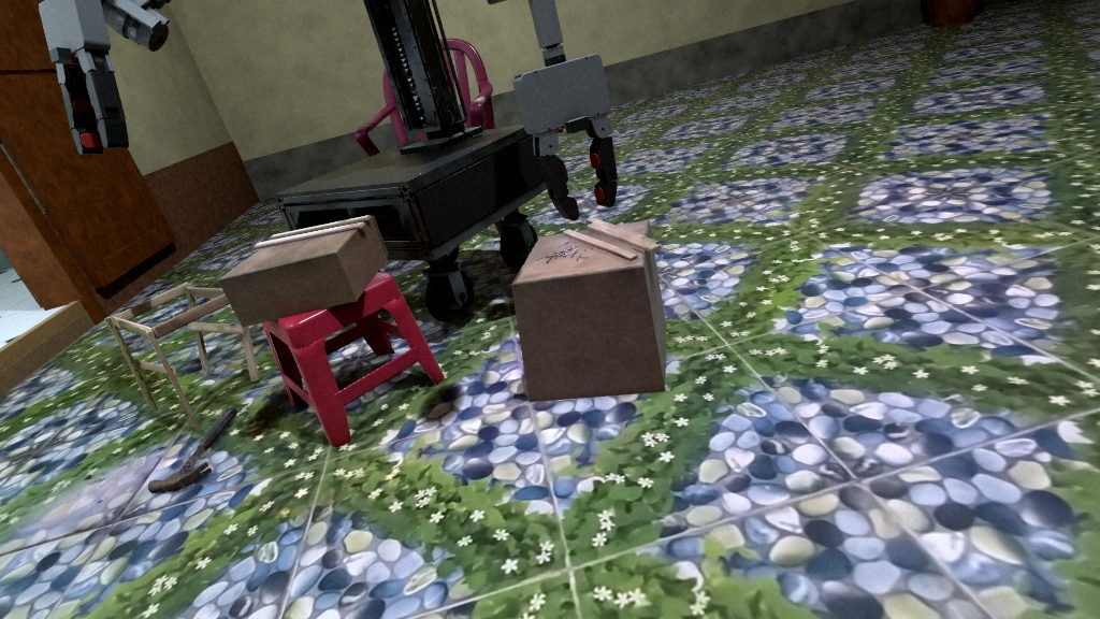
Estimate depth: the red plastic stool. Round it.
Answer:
107 cm
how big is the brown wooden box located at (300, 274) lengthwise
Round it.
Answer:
33 cm
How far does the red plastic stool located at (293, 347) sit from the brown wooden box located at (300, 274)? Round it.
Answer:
14 cm
